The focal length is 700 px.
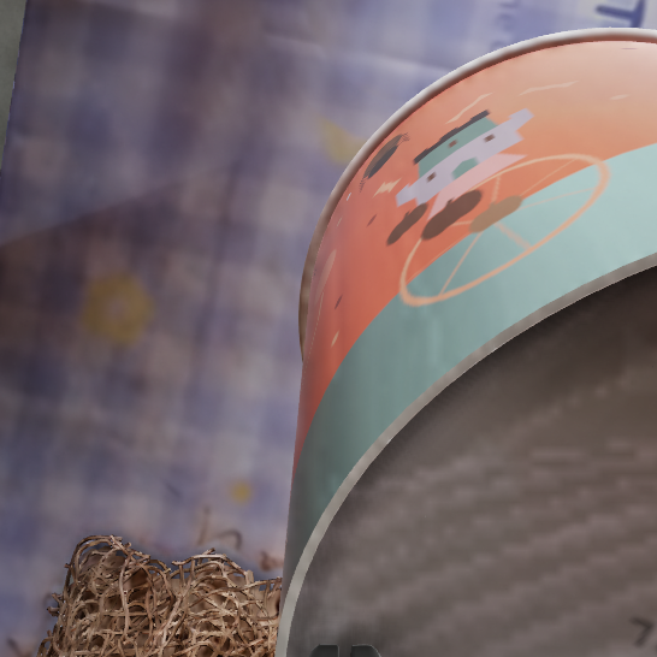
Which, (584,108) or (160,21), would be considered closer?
(584,108)

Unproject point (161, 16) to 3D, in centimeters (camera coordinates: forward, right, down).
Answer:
(34.9, -8.2, -15.3)

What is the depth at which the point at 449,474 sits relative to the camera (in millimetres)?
85

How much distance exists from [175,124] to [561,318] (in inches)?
12.18

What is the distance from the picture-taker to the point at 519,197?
95 mm

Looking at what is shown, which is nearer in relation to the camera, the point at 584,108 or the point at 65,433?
the point at 584,108

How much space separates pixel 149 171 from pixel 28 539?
0.202 m

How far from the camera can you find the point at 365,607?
93mm

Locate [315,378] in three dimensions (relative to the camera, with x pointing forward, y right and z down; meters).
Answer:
(0.120, -0.002, 0.009)

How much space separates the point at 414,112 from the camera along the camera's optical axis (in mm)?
188

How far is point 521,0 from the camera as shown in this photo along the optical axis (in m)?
0.342

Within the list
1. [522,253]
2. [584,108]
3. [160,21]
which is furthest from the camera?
[160,21]

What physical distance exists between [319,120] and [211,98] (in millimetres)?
55

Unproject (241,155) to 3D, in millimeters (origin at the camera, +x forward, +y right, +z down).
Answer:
(351, -43, -86)

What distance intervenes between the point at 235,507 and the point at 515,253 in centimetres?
30.5

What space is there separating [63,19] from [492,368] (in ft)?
1.137

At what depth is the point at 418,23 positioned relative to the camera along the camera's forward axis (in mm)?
345

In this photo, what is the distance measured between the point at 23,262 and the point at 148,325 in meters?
0.071

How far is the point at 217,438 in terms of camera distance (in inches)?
14.14

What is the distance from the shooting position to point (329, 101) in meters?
0.348

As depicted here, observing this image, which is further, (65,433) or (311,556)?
(65,433)

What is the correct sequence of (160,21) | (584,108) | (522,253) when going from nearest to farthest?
(522,253)
(584,108)
(160,21)

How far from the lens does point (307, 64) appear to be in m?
0.348
